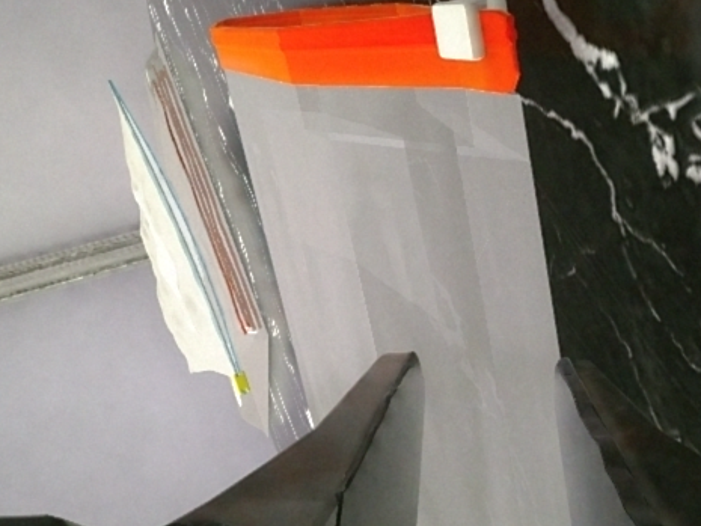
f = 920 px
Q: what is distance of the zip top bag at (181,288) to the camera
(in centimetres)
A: about 74.0 cm
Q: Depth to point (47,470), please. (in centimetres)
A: about 88.3 cm
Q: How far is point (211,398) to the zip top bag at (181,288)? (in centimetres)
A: about 22.1 cm
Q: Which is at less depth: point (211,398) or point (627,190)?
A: point (627,190)
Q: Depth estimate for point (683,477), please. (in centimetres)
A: about 9.2 cm
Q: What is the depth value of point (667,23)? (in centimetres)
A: about 13.7 cm
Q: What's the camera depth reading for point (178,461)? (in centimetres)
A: about 89.0 cm
